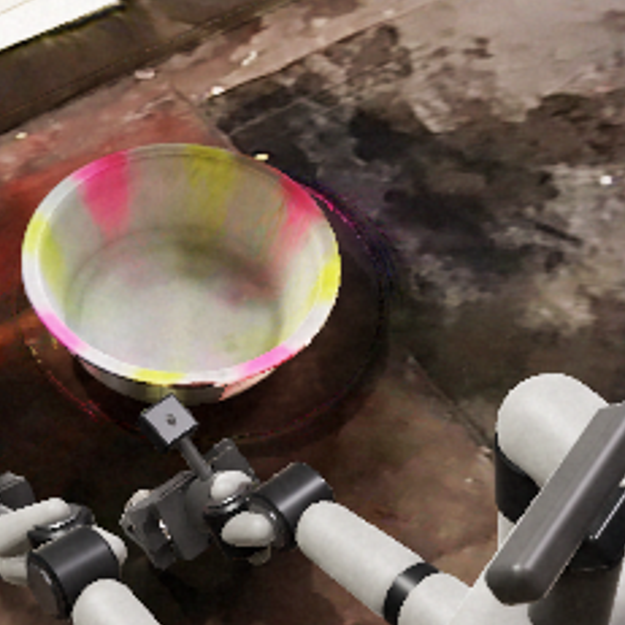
Q: Give me the range from the camera to the pink yellow white basin at (123, 266). No need to be exact. Don't use digits.
A: Three hundred twenty-three centimetres
Q: Measured from the camera, is the spot at pixel (407, 117) farther than the spot at pixel (528, 472)?
A: Yes
Q: Please determine how far apart the pink yellow white basin at (123, 266) and the spot at pixel (147, 234) are. No need to be exact. Don't use digits.
A: Five centimetres
Q: 600 centimetres: is the spot at pixel (147, 234) farther than that from the camera?
A: No
